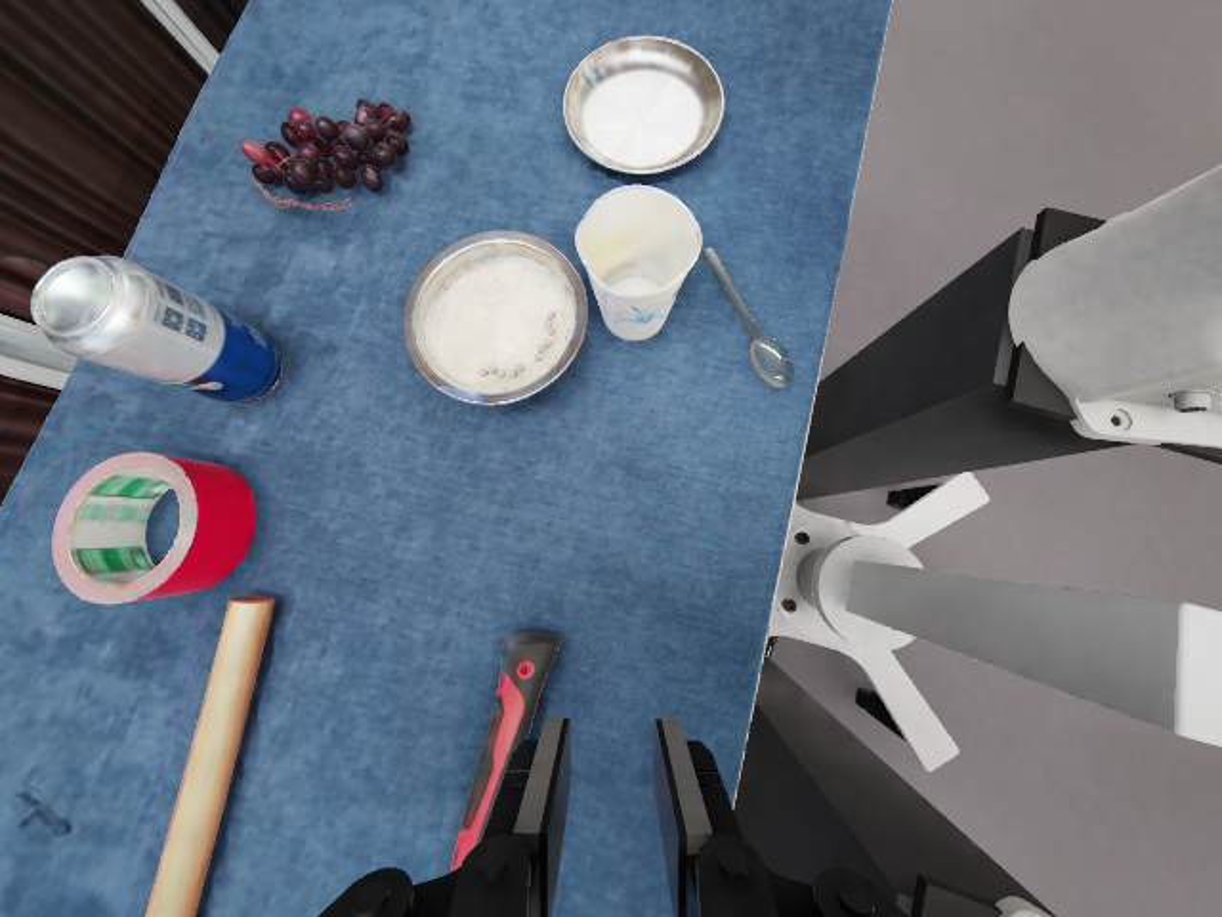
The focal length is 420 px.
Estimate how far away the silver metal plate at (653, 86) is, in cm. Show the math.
Physical size: about 13.8 cm
Edges: (563, 105), (723, 105)
Size in pixels = 723 - 563 = 160 px
Depth = focal length * physical size / size in pixels = 420 * 13.8 / 160 = 36.2 cm
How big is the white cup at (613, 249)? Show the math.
Physical size: about 7.4 cm
Edges: (576, 230), (681, 284)
Size in pixels = sqrt((681 - 576)^2 + (284 - 230)^2) = 118 px
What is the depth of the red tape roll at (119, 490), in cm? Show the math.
Physical size: about 9.7 cm
Edges: (153, 453), (153, 597)
Size in pixels = 597 - 453 = 144 px
Depth = focal length * physical size / size in pixels = 420 * 9.7 / 144 = 28.3 cm
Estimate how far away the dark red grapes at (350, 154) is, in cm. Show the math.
Physical size: about 13.2 cm
Edges: (252, 168), (408, 146)
Size in pixels = sqrt((408 - 252)^2 + (168 - 146)^2) = 158 px
Depth = focal length * physical size / size in pixels = 420 * 13.2 / 158 = 35.1 cm
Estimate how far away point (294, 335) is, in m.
0.348
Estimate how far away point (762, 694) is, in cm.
61.3
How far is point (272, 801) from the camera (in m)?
0.289
